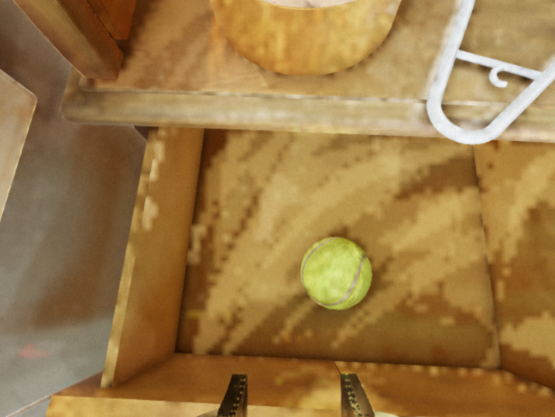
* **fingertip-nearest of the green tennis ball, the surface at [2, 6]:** The green tennis ball
